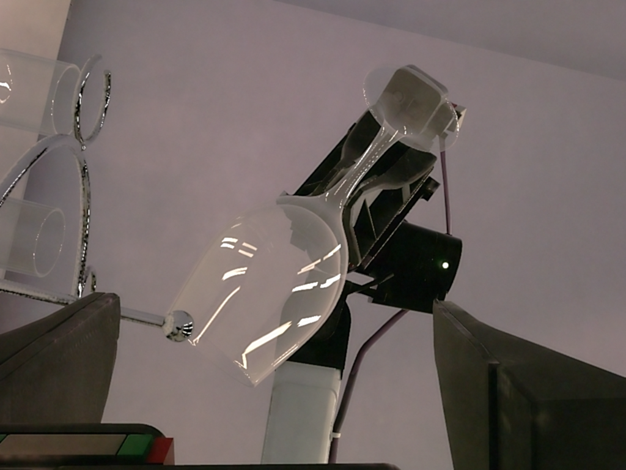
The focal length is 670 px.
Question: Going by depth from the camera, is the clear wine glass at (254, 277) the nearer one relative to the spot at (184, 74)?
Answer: Yep

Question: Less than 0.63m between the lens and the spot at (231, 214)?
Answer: Nope

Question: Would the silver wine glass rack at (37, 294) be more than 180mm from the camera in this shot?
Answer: Yep

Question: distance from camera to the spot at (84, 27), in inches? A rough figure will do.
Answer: ~34in

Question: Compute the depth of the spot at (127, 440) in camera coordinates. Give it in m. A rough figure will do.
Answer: ~0.10m

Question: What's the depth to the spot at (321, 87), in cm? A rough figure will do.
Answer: ~86cm

